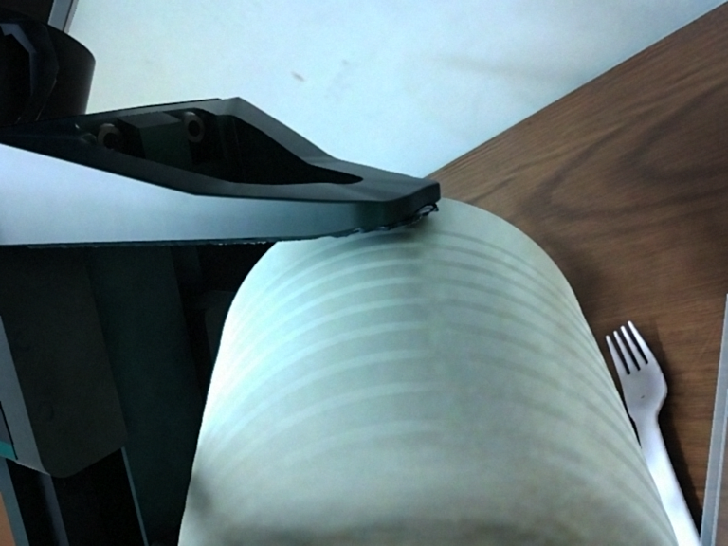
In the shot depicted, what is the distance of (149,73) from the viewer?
0.732m

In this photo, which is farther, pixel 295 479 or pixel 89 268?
pixel 89 268

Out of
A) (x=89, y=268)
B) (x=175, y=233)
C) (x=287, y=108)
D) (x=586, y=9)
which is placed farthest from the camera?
(x=287, y=108)

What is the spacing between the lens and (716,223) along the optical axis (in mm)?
395

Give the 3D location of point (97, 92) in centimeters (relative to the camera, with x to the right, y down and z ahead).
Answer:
(-28.8, -19.5, 79.3)

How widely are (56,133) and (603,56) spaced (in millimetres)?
489

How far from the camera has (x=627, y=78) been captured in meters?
0.527

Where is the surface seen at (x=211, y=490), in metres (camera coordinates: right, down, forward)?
(-0.017, 0.024, 0.080)

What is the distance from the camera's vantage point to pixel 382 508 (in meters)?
0.065

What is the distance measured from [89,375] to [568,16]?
18.23 inches

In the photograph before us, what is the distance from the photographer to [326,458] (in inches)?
2.74

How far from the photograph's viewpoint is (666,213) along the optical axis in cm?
43.0

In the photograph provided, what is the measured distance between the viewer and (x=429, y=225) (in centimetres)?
12.4

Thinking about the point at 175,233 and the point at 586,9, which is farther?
the point at 586,9

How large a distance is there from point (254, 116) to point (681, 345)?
293 mm

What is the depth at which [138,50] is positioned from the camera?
703 millimetres

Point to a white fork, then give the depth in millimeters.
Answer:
[643,397], 379 millimeters

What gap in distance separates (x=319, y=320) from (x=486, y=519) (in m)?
0.040
